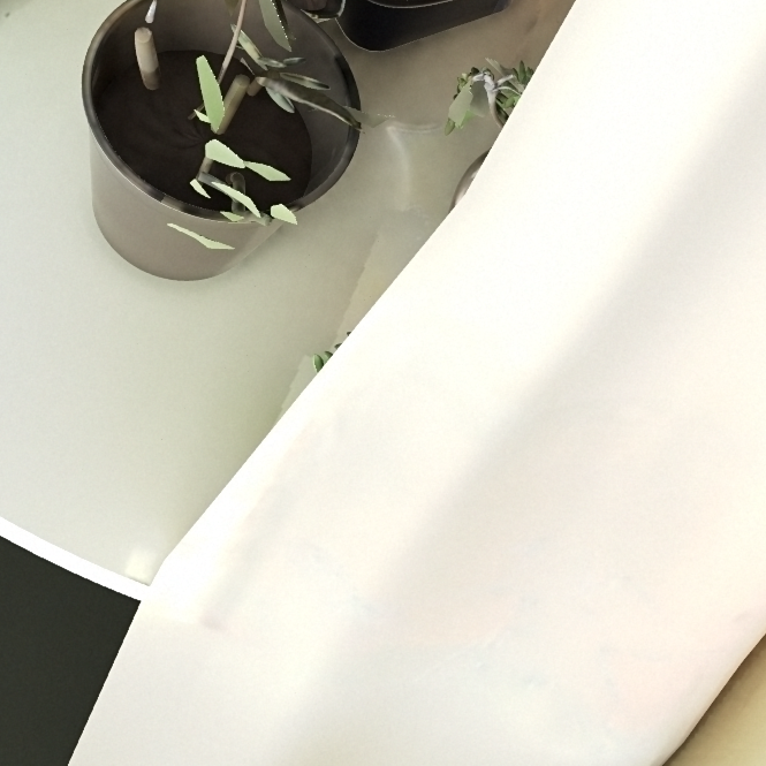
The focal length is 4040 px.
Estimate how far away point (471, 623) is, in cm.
198.1
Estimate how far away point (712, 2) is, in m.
1.516
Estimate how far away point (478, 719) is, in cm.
206.8
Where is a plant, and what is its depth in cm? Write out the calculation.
Pixel: (183, 73)
Edges: (92, 194), (325, 31)
Span in pixels = sqrt((325 - 92)^2 + (194 - 31)^2) = 284 px
True span ≈ 14.6 cm
Distance from the camera = focal length * true span / span in pixels = 4040 * 14.6 / 284 = 207.7 cm
